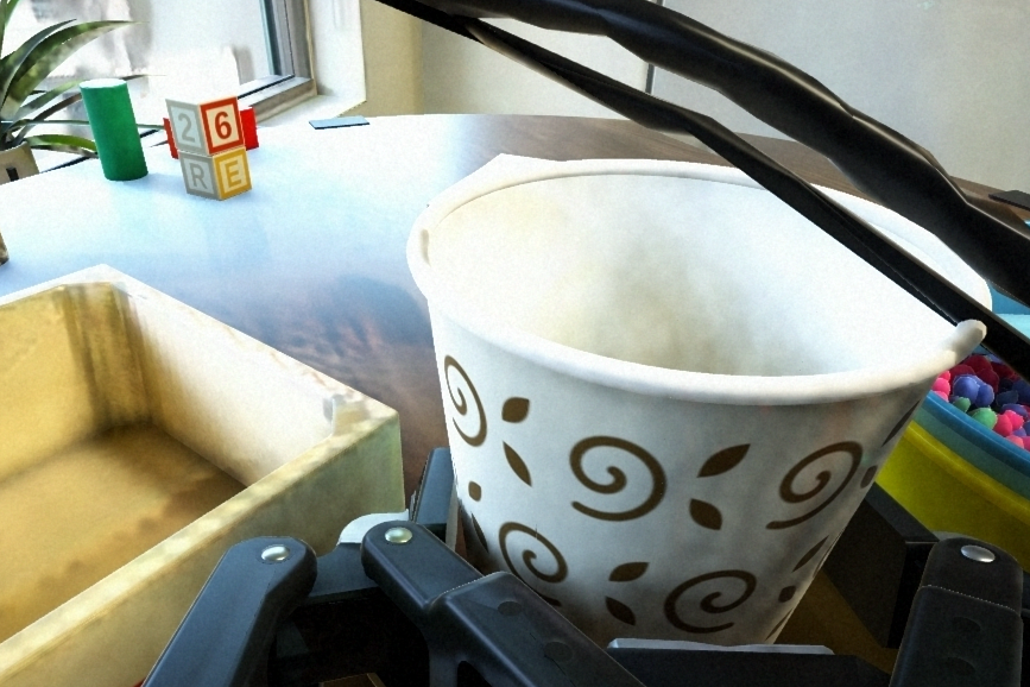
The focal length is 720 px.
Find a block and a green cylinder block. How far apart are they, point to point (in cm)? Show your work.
Block: pixel (219, 125), depth ≈ 43.8 cm
Green cylinder block: pixel (127, 146), depth ≈ 47.7 cm
Offset in the image plane ≈ 7.5 cm
Depth offset = 47.7 - 43.8 = 3.9 cm
Straight-line distance = √(offset in the image plane² + depth offset²) = √(7.5² + 3.9²) = 8.5 cm
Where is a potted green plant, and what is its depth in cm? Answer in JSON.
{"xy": [4, 96], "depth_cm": 76.6}
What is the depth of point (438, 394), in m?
0.28
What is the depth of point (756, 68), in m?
0.08
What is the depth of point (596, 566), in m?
0.11
